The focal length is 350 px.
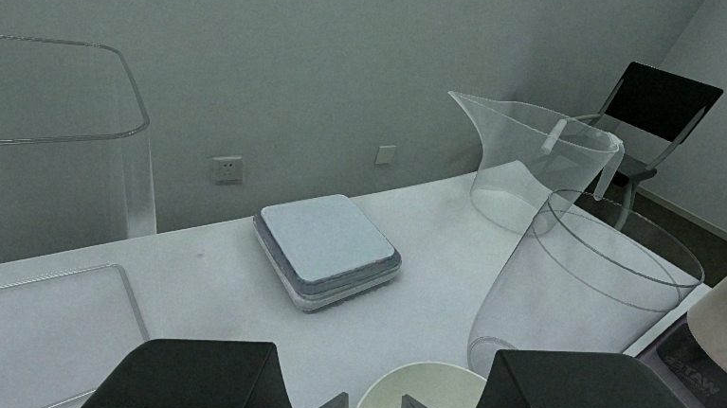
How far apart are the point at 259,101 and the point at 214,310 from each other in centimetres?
90.3

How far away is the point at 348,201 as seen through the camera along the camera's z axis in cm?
38.8

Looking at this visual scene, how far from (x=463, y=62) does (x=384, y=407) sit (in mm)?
1473

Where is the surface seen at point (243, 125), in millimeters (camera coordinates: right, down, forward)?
(-375, -245, 1071)

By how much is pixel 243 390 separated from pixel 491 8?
161.6cm

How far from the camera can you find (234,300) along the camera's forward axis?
28.1cm

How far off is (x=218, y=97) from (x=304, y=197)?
527 mm

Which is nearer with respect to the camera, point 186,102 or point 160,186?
point 186,102

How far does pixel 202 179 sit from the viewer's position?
1103 millimetres

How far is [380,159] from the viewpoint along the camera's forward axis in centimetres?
149.7

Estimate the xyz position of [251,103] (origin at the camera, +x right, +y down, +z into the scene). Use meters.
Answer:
(-0.341, -0.305, 1.045)

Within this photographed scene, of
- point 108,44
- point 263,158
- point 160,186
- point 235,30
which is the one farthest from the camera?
point 263,158

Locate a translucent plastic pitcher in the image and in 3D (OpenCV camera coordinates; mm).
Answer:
(514, 167), at (187, -46, 430)

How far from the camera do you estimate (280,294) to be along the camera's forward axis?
0.30 m

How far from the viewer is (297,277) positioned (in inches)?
11.32

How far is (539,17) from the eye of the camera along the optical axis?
5.057 feet

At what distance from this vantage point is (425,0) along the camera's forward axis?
1165 millimetres

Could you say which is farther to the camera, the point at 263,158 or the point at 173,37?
the point at 263,158
